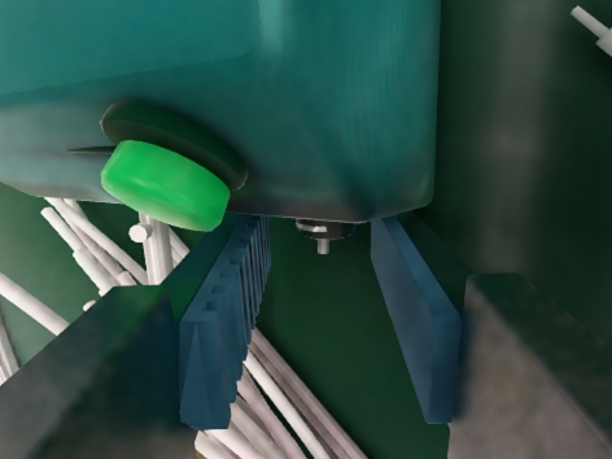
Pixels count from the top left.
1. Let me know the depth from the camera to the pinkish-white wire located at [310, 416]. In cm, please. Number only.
12.5
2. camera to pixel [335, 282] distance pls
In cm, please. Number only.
11.0
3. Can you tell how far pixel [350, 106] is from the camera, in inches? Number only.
1.6
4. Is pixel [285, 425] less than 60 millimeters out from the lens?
No.
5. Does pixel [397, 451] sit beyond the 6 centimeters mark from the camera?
Yes.
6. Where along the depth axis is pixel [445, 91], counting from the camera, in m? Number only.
0.079
